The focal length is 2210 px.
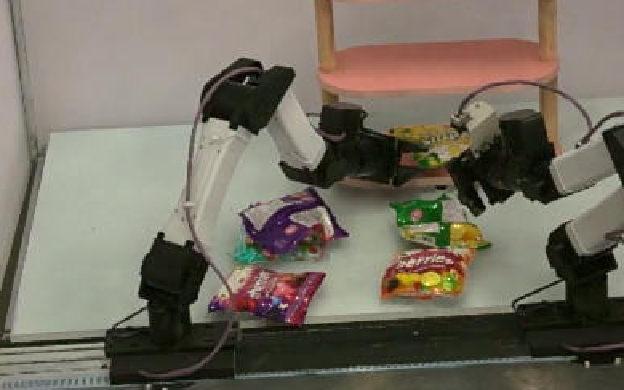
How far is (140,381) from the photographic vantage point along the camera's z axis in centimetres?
320.5

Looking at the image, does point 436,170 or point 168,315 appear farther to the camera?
point 436,170

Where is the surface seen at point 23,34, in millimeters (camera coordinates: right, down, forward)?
(-509, -283, 3882)

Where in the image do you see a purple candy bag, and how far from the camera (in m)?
[274, 230], 3.503 m

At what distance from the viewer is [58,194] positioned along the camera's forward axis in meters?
3.764

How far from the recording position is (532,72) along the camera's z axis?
3610 millimetres

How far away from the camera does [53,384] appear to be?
3.220 metres

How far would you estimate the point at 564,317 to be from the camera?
3.244m

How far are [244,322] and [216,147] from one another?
0.290 meters

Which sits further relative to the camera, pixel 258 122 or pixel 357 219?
pixel 357 219

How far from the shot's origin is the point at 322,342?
3278mm

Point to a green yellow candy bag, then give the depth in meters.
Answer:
(442, 216), 3.540 meters

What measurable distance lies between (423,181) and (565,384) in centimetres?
62.7

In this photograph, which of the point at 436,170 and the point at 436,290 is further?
the point at 436,170

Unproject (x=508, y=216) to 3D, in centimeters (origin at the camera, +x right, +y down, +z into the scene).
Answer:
(31.8, 3.5, 359.2)

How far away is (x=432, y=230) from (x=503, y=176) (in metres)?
0.216

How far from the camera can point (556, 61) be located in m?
3.643

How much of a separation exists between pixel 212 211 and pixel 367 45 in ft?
2.078

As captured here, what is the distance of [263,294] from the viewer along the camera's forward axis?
3.348 metres
